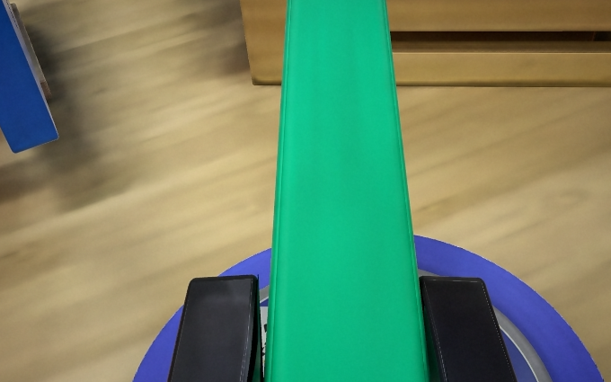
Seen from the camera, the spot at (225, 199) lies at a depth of 9.8 inches.
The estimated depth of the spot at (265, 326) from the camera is 7.0 inches.
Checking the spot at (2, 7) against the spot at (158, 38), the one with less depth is the spot at (2, 7).
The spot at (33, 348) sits 8.3 inches from the camera.
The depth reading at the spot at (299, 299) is 2.7 inches.
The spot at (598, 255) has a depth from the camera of 8.7 inches.
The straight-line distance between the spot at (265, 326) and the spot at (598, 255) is 4.3 inches.
